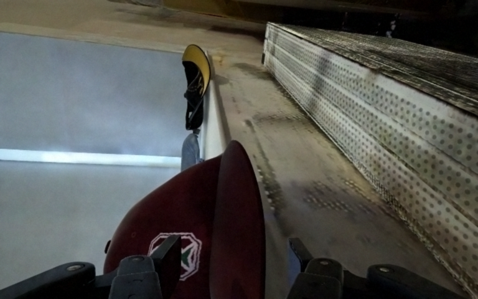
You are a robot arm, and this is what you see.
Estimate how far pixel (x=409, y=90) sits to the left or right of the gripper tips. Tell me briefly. Estimate: 0.172 m to the right.
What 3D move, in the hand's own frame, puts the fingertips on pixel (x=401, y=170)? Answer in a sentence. It needs 0.169 m to the right, 0.041 m up and 0.123 m forward.
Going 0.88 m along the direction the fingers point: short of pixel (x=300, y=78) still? no
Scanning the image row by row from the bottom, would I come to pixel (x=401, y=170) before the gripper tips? No.
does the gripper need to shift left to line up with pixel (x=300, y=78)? no
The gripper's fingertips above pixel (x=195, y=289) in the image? Yes.
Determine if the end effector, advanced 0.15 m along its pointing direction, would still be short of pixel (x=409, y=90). no
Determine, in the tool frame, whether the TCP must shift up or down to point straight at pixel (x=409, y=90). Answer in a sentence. In the tool frame, the vertical direction toward pixel (x=409, y=90) is up.
